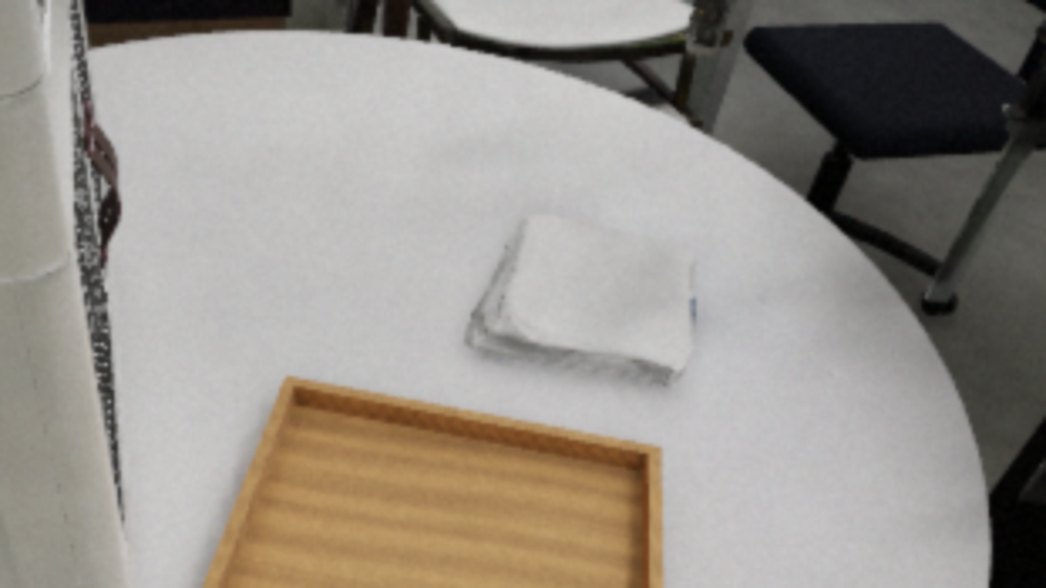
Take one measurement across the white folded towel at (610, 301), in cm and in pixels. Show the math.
Real span ≈ 15.3 cm
Endpoints: (491, 278), (696, 319)
Span in the image = √((696 - 491)² + (319 - 278)²) = 209 px
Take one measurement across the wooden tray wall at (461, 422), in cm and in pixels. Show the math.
Real span ≈ 22.2 cm
Endpoints: (296, 391), (645, 458)
Span in the image = √((645 - 296)² + (458 - 391)²) = 355 px
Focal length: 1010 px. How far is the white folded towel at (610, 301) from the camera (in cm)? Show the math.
Distance = focal length · real span / span in the image = 1010 · 15.3 / 209 = 73.9 cm
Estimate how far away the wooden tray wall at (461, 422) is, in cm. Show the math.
Distance = focal length · real span / span in the image = 1010 · 22.2 / 355 = 63.2 cm
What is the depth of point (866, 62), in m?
1.813
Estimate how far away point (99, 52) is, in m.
1.007
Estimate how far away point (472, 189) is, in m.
0.872
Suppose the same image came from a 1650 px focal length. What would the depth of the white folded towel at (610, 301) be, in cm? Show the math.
Distance = focal length · real span / span in the image = 1650 · 15.3 / 209 = 120.8 cm
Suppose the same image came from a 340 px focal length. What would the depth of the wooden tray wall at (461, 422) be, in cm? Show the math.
Distance = focal length · real span / span in the image = 340 · 22.2 / 355 = 21.3 cm
